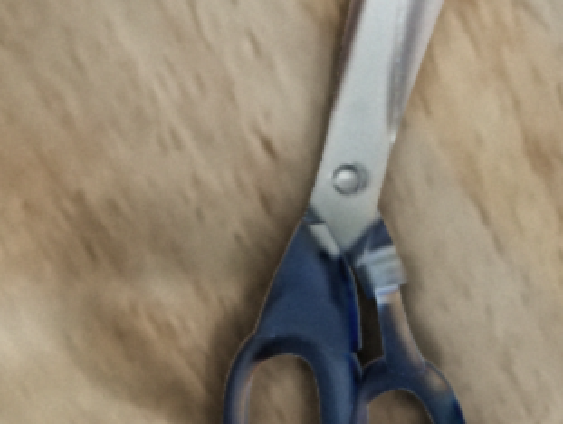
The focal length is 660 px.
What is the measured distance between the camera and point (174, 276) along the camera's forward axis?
8.20 inches

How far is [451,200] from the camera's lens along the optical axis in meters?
0.198

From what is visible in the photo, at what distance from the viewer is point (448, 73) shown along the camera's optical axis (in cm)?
19.0

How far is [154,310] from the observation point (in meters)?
0.211

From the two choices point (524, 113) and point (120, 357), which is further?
point (120, 357)

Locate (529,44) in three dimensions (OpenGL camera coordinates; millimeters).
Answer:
(71, 48, -186)

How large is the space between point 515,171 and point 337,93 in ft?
0.196

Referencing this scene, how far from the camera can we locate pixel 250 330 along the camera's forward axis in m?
0.211

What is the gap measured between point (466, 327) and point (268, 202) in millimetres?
75

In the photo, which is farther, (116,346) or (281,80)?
(116,346)

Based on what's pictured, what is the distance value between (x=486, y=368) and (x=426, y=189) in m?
0.064

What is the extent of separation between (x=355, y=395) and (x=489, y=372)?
0.155 ft

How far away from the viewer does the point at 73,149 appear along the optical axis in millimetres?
201

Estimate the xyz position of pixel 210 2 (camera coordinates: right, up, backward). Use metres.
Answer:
(-0.019, 0.058, -0.190)

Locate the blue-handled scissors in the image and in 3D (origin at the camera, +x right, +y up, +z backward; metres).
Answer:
(323, 298), at (0.012, -0.025, -0.193)

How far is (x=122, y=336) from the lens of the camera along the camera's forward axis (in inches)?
8.41

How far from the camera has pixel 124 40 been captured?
193 millimetres
